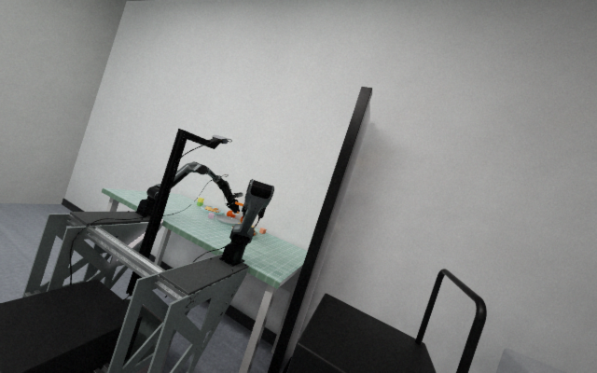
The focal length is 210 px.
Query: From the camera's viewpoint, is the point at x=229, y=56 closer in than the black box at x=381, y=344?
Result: nope
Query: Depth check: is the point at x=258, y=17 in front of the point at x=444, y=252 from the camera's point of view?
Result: nope
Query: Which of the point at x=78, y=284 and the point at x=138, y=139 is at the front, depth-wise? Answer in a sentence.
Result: In the comparison between the point at x=78, y=284 and the point at x=138, y=139, the closer to the camera is the point at x=78, y=284.
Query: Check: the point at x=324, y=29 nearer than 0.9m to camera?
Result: nope
